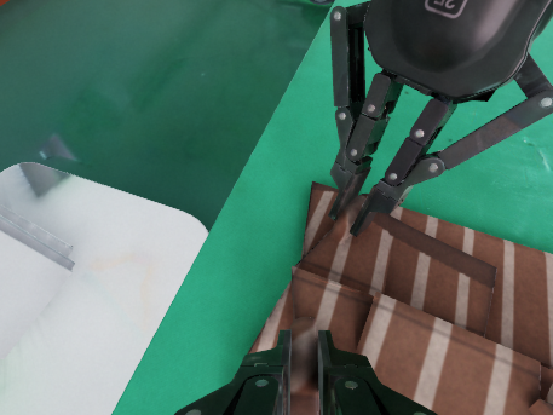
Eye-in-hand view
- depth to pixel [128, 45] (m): 1.61
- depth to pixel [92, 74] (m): 1.50
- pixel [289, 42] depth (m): 1.53
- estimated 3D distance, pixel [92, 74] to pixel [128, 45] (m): 0.25
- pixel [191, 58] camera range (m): 1.52
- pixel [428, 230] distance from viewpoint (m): 0.22
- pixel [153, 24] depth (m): 1.70
